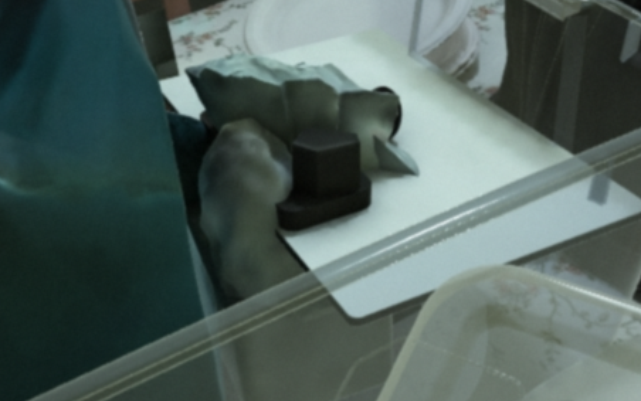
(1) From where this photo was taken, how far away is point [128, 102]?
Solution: Approx. 0.41 m.
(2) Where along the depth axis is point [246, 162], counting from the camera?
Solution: Approx. 0.49 m.
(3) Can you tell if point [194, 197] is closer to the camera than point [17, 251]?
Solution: Nope.
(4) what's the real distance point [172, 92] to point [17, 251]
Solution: Approx. 0.32 m.
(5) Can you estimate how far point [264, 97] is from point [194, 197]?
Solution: Approx. 0.14 m.
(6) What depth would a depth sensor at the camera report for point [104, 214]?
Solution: Approx. 0.36 m.
